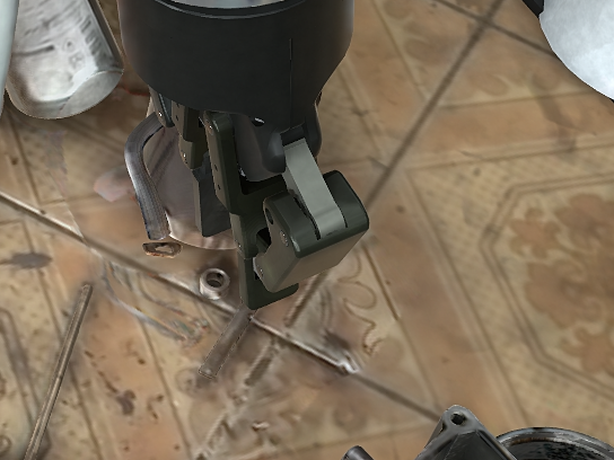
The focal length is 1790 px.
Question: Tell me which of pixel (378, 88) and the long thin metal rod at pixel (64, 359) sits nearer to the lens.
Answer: long thin metal rod at pixel (64, 359)

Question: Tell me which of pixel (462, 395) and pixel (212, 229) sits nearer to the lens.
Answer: pixel (212, 229)

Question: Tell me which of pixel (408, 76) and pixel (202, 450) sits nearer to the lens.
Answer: pixel (202, 450)

